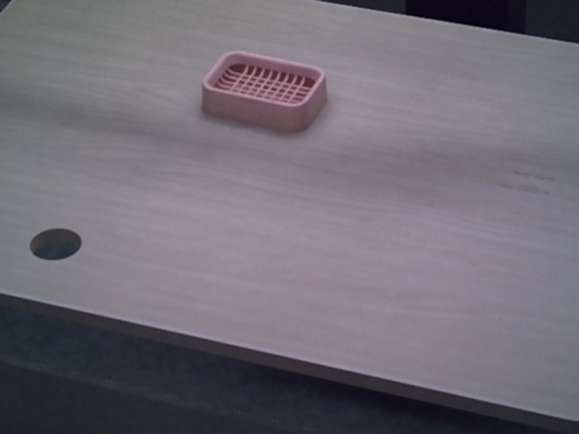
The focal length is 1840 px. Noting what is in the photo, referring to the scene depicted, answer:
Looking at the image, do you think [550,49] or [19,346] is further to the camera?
[19,346]

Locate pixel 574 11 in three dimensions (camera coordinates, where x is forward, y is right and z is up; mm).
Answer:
(2686, 416, 300)

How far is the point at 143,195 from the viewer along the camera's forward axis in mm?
1841

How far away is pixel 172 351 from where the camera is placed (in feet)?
8.499

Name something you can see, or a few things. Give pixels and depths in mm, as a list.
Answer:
- pink soap dish (268,105): 1915 mm

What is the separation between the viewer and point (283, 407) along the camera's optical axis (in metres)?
2.494

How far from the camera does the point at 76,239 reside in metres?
1.798

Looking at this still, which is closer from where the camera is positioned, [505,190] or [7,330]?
[505,190]

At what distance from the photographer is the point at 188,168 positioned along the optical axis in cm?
187.6

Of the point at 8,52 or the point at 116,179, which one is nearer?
the point at 116,179

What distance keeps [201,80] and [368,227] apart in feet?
1.042

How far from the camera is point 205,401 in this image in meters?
2.507

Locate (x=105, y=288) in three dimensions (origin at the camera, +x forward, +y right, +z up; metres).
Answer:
(1.724, -0.173, -0.067)

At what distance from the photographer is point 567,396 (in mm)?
1595

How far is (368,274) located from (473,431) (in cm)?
77.2

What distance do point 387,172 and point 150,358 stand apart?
81.0 centimetres

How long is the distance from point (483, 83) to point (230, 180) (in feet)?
1.044

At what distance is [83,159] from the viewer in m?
1.893
